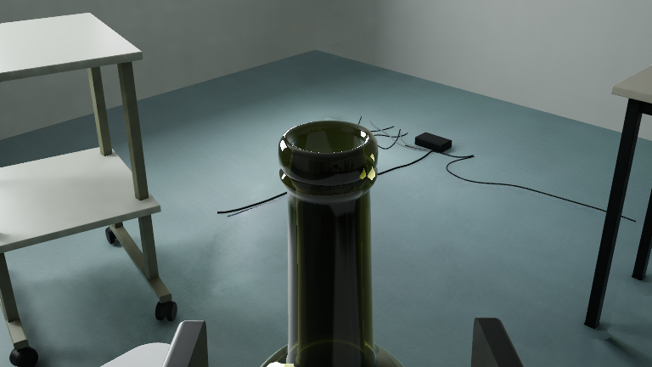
From the side table at (x=640, y=84) to the trolley at (x=48, y=208) it is five feet.
From point (x=51, y=235) to the wine bottle at (x=334, y=244) it is six feet.
From point (x=628, y=137) to point (x=19, y=338) it is five feet.
From point (x=205, y=341) to point (x=381, y=322) it is seven feet.
